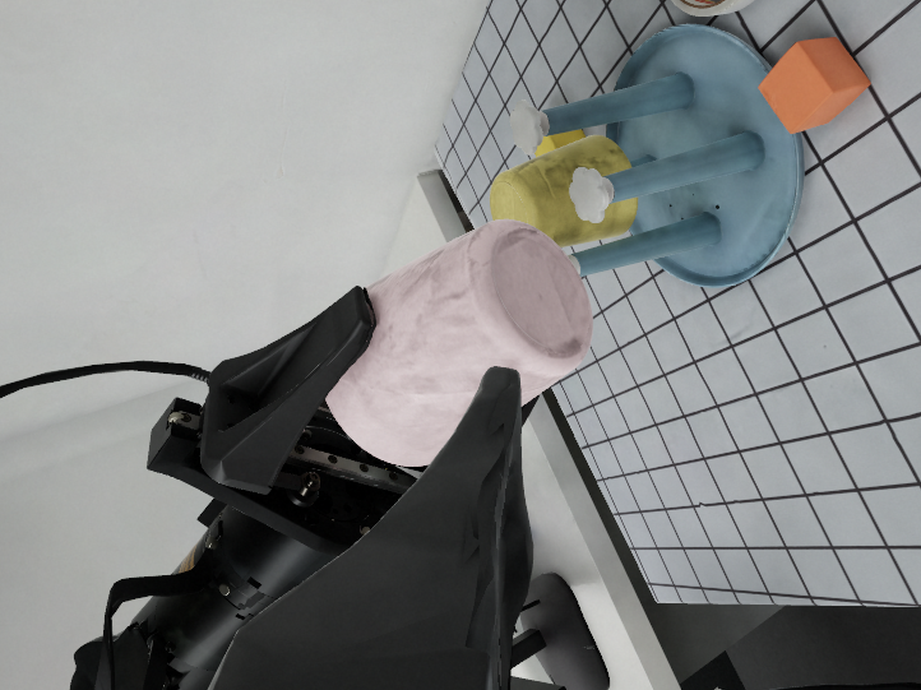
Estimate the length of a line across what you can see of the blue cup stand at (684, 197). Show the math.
Real span ≈ 18.1 cm
Edge pixels: (625, 65), (724, 286)
Span in the image = sqrt((724 - 625)^2 + (286 - 65)^2) = 242 px
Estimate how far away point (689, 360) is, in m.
0.552
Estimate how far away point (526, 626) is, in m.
1.039
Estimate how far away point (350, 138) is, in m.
0.768
